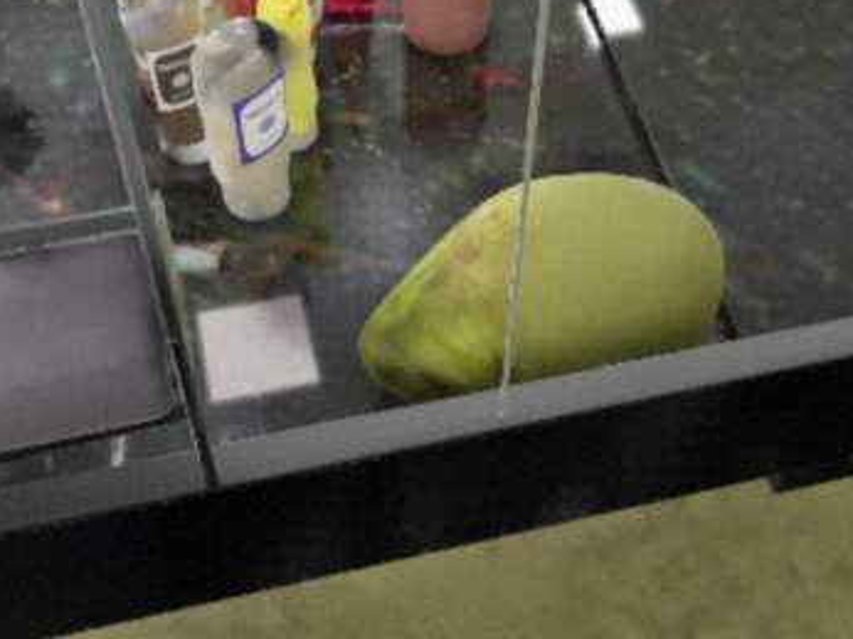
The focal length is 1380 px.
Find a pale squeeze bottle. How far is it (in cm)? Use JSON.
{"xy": [247, 136], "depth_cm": 93.3}
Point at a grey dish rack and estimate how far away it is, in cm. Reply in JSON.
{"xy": [163, 284], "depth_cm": 59.4}
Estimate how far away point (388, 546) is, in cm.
83.2
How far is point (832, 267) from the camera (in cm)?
98.5
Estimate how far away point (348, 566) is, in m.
0.839
